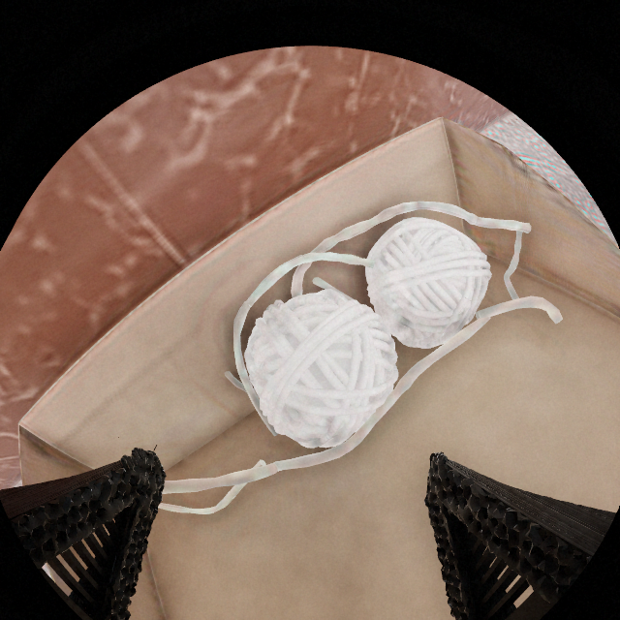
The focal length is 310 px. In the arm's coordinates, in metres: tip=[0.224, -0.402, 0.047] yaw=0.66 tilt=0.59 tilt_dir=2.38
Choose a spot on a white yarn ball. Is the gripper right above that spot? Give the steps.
White yarn ball: at (300, 378)
Spot straight below the gripper: (302, 464)
Error right in the picture ≈ 0.001 m
Error up in the picture ≈ 0.036 m
Picture right, in the arm's axes = (cos(yaw), sin(yaw)) = (cos(0.66), sin(0.66)) = (0.790, 0.613)
Picture up, in the arm's axes = (-sin(yaw), cos(yaw)) = (-0.613, 0.790)
Move = error right × picture right + error up × picture up = 0.001 × (0.790, 0.613) + 0.036 × (-0.613, 0.790) = (-0.021, 0.029) m
New position = tip + move = (0.224, -0.402) + (-0.021, 0.029) = (0.203, -0.373) m
Length of the move = √((-0.021)² + 0.029²) = 0.036 m
Lined up (within 0.02 m)? 0.036 ≥ 0.02, so no
